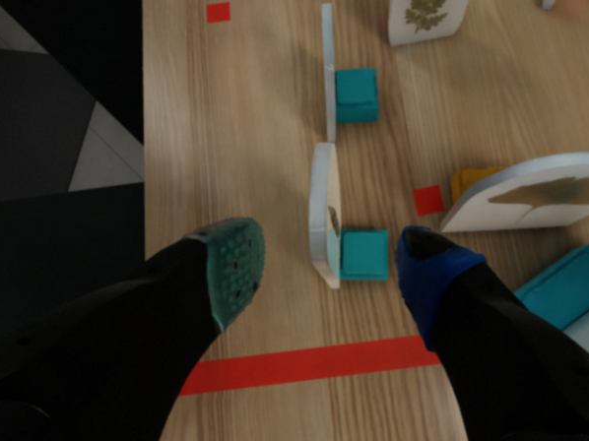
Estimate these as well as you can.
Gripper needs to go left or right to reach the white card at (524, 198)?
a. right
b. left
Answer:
a.
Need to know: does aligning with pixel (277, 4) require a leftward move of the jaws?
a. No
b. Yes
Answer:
b.
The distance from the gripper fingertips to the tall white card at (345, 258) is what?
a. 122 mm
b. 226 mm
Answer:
a.
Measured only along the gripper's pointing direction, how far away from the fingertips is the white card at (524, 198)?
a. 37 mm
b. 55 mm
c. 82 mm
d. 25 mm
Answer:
c.
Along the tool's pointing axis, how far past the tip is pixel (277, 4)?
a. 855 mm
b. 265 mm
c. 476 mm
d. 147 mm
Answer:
b.
